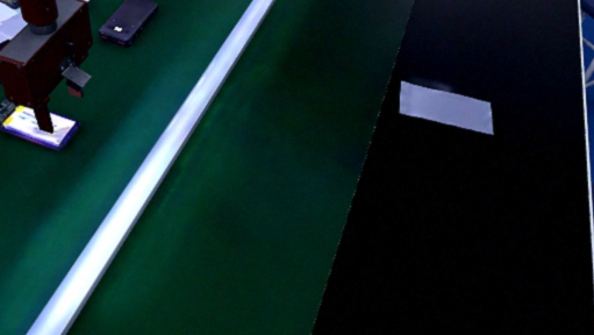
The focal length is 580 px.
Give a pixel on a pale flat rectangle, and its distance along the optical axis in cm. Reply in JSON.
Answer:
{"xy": [469, 115], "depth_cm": 114.8}

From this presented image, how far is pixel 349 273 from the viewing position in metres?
0.89

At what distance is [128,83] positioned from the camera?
108.0 cm

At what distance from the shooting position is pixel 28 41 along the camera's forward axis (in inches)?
31.14

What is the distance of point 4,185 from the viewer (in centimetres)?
90.2

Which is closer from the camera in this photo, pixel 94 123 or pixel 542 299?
pixel 542 299

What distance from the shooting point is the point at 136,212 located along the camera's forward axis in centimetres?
89.1

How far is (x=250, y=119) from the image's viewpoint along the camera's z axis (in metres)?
1.07

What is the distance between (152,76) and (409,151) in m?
0.50

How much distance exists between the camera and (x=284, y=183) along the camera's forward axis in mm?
985

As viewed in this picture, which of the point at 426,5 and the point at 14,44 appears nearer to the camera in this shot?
the point at 14,44

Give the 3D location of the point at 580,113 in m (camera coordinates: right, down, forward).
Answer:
(0.589, -0.112, 1.207)

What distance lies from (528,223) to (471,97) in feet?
1.01

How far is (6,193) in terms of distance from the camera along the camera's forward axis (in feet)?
2.93

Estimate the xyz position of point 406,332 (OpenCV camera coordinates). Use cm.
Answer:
(15.5, 23.2, 83.9)

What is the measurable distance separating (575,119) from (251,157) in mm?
681

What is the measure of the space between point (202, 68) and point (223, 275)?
1.482ft

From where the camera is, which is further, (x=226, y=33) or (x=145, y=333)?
(x=226, y=33)
